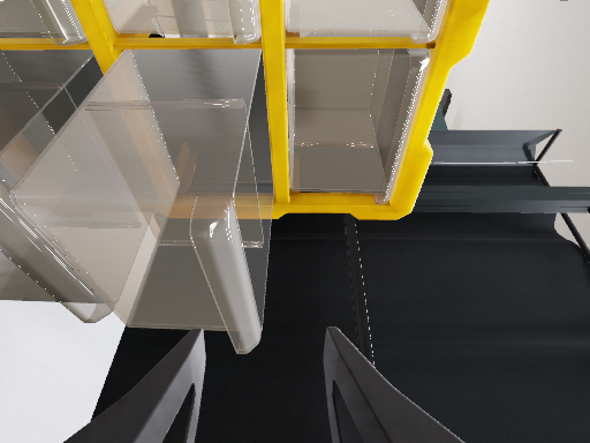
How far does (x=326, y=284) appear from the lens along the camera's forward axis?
140.6cm

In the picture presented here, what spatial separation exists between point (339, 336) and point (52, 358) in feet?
1.070

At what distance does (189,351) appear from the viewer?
0.276 feet

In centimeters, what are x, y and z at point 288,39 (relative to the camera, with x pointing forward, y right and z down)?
(18.6, -0.4, -10.1)

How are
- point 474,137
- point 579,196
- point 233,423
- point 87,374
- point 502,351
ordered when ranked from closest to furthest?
1. point 87,374
2. point 233,423
3. point 502,351
4. point 579,196
5. point 474,137

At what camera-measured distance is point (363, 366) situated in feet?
0.257

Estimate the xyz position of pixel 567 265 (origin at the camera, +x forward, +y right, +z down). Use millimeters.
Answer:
(1423, 1154, 188)

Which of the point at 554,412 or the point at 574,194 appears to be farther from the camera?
the point at 574,194

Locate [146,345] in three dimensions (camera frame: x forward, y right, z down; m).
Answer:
(1.279, -0.564, 0.472)

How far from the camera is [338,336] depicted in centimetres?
9.5

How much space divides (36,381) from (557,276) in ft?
5.683

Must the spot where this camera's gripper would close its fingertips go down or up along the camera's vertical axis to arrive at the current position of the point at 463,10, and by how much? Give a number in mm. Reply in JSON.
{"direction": "up", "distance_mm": 141}

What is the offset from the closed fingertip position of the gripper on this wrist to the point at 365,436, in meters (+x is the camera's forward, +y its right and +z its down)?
(-0.039, 0.023, 0.004)

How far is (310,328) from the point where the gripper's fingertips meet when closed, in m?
1.254

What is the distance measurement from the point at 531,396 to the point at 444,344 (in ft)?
1.024

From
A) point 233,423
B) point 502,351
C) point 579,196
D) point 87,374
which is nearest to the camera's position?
point 87,374

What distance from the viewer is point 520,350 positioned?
3.961 feet

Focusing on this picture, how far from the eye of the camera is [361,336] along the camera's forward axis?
1032mm

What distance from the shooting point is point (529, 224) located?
1.631m

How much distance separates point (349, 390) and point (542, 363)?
1.491 m

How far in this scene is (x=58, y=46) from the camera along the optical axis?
18.7 centimetres

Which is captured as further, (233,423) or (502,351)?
(502,351)

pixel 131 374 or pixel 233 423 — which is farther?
pixel 131 374

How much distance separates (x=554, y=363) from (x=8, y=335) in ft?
5.039

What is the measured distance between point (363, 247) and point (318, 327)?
0.412m

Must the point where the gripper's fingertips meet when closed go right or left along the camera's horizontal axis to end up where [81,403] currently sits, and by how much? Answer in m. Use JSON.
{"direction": "left", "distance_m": 0.210}

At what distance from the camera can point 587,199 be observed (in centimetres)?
137.9
